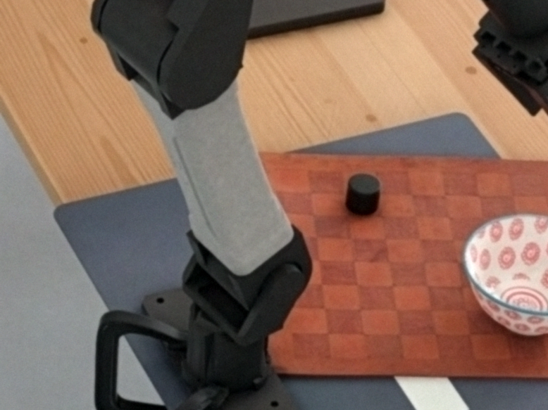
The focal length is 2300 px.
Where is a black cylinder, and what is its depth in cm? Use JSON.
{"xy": [365, 185], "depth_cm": 196.2}
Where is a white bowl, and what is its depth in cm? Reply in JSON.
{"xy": [532, 263], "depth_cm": 191.0}
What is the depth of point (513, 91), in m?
1.830
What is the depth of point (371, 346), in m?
1.850
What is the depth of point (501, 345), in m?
1.865
